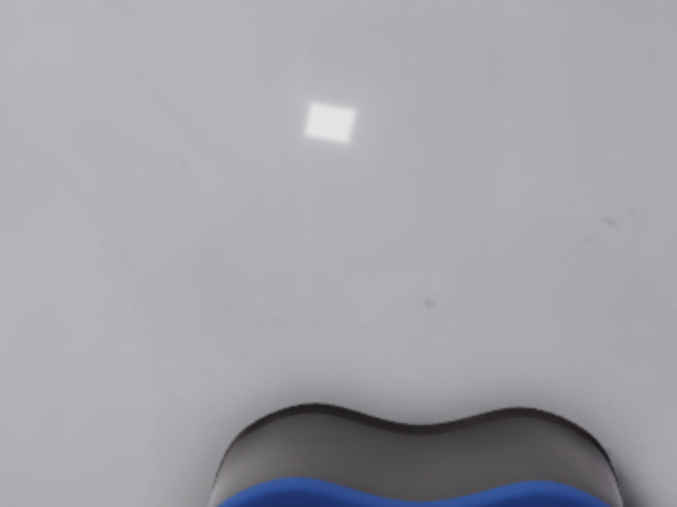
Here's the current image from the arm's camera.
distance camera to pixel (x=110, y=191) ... 91 millimetres
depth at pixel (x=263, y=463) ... 83 millimetres
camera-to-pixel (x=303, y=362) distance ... 93 millimetres
